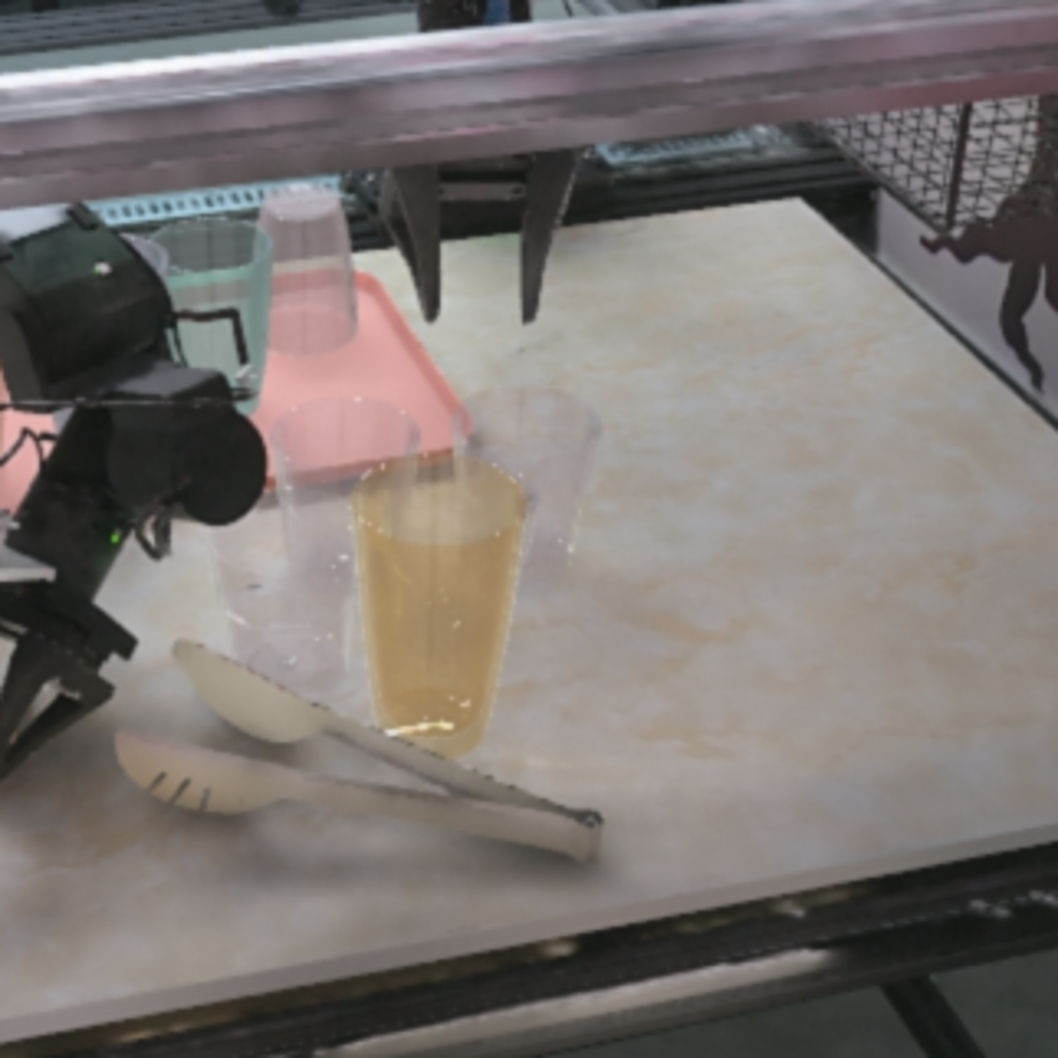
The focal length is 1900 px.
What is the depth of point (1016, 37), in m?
0.621
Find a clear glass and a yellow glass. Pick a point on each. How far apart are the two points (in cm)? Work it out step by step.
Clear glass: at (560, 464), depth ≈ 103.0 cm
Yellow glass: at (432, 514), depth ≈ 95.7 cm
Difference in the image plane ≈ 8.1 cm
Depth difference = 103.0 - 95.7 = 7.3 cm
Distance = sqrt(difference in the image plane^2 + depth difference^2) = sqrt(8.1^2 + 7.3^2) = 10.9 cm
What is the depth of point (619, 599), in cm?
107.6
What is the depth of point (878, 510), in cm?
114.2
